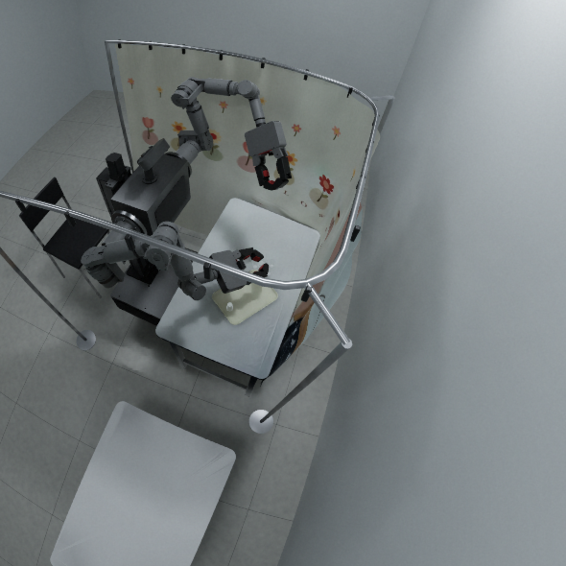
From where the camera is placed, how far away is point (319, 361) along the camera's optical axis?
2.314 metres

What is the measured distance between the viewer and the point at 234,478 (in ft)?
6.015

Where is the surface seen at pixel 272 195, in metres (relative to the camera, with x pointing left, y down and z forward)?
(0.054, -0.506, 1.879)

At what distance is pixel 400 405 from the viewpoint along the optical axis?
3.684 ft

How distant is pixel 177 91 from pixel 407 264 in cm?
130.4

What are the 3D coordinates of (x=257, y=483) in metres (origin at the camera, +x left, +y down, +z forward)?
(0.139, 1.268, 1.838)

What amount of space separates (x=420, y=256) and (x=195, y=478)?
136.7 cm

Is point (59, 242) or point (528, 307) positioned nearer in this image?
point (528, 307)

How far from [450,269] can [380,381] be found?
60.3 centimetres

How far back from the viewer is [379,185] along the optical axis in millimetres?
2738

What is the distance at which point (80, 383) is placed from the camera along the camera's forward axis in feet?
6.328

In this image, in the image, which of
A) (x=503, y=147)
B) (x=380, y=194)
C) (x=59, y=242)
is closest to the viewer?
(x=503, y=147)

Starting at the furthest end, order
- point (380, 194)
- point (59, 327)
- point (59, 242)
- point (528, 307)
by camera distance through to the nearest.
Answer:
point (380, 194)
point (59, 327)
point (59, 242)
point (528, 307)

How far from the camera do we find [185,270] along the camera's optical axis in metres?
1.151

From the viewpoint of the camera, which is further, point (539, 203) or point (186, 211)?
point (186, 211)

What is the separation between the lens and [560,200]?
56.9 cm

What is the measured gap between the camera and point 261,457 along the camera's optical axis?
6.328 ft

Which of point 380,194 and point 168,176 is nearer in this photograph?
point 168,176

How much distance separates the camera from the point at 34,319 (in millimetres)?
2063

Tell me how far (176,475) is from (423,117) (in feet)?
7.839

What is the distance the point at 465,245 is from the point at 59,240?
234.9cm

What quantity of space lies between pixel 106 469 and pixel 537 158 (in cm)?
188.2

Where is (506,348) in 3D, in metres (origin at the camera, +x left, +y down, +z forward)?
(-0.536, 0.151, 0.665)
